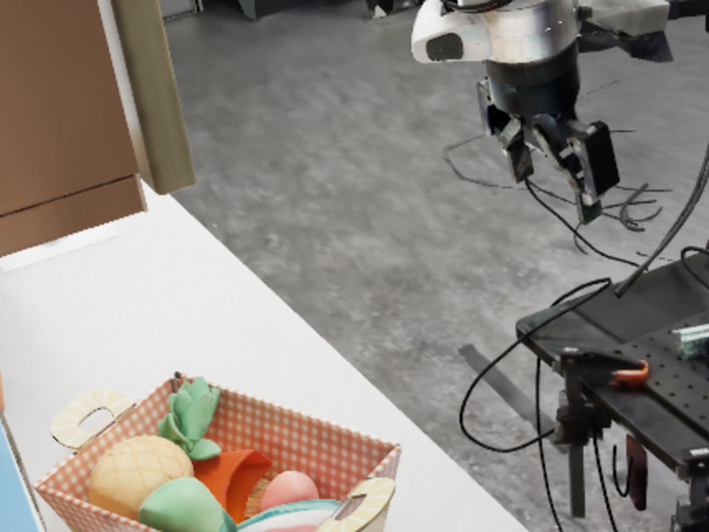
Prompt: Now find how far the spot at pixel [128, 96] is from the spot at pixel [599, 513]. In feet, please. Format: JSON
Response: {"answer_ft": 6.4}

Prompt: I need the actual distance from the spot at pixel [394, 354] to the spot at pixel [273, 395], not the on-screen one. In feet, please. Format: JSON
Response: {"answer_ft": 5.4}

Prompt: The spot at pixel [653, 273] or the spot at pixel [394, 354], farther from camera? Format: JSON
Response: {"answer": "spot at pixel [394, 354]"}

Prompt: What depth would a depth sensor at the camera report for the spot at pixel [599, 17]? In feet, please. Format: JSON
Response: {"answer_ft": 2.9}

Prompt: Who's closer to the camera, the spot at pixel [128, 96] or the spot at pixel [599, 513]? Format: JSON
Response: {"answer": "spot at pixel [128, 96]"}

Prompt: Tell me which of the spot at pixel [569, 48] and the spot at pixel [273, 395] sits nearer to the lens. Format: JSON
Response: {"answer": "spot at pixel [569, 48]"}

